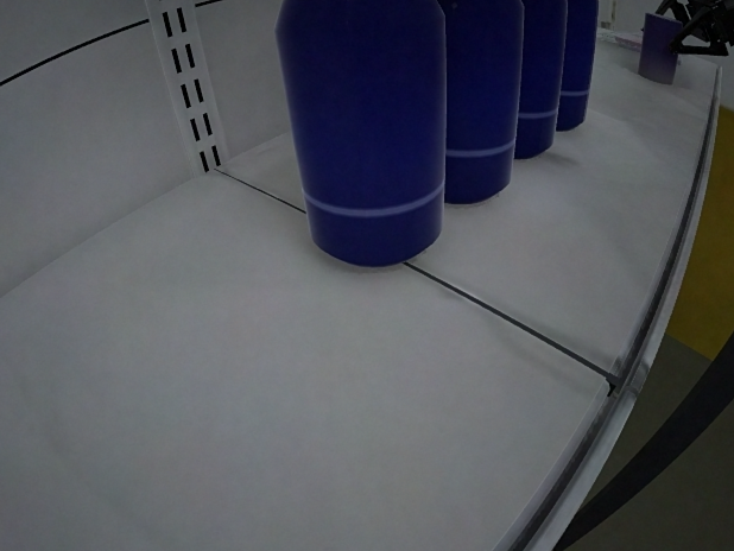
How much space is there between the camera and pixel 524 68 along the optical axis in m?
0.224

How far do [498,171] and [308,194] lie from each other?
0.101 meters

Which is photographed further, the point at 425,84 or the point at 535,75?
the point at 535,75

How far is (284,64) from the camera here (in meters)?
0.145

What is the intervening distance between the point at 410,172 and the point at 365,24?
59 mm

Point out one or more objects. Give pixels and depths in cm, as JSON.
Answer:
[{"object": "small purple can", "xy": [660, 68], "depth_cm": 42.6}]

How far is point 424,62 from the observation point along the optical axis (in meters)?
0.138

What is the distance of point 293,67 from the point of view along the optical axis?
0.461 ft

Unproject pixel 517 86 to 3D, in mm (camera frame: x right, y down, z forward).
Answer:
(74, -93, 193)

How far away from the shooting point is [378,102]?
140 millimetres

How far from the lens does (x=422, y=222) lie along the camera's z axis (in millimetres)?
181

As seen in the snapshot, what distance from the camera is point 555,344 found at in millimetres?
158

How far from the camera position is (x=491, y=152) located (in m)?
0.206

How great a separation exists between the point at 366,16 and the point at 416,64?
0.024 metres

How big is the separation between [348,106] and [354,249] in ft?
0.207

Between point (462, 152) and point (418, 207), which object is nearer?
point (418, 207)

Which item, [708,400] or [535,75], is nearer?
[535,75]

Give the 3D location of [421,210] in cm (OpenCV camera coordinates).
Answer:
(2.2, -2.6, 17.6)
